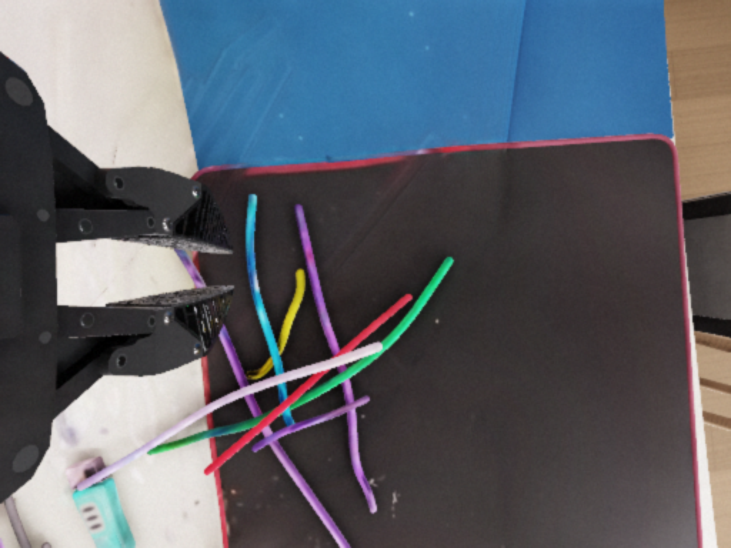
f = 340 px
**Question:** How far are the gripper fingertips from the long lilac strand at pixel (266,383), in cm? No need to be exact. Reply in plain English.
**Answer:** The straight-line distance between the gripper tips and the long lilac strand at pixel (266,383) is 9 centimeters.

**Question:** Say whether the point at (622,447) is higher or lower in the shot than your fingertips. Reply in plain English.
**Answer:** The point at (622,447) is lower in the shot.

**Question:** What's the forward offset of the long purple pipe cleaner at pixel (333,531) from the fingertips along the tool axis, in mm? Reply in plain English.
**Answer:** The gripper's remaining advance to be level with the long purple pipe cleaner at pixel (333,531) is 66 millimeters.

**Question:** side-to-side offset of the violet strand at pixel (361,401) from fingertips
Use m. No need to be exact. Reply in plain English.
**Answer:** The TCP must translate sideways to align with the violet strand at pixel (361,401), by 0.07 meters right.

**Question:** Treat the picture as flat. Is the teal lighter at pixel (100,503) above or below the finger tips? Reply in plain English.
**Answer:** In the picture, the teal lighter at pixel (100,503) is below the finger tips.

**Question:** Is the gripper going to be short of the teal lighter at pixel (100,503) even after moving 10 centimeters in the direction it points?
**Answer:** nope

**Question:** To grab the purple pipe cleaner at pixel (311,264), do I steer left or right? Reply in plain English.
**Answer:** With the gripper as reference, the purple pipe cleaner at pixel (311,264) sits to the right.

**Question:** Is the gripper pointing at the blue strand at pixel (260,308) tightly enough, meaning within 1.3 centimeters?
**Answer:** nope

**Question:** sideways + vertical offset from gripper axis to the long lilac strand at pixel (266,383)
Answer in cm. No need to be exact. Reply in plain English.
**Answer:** The alignment correction needed for the long lilac strand at pixel (266,383) in the gripper's frame is 1 centimeter right and 8 centimeters down.

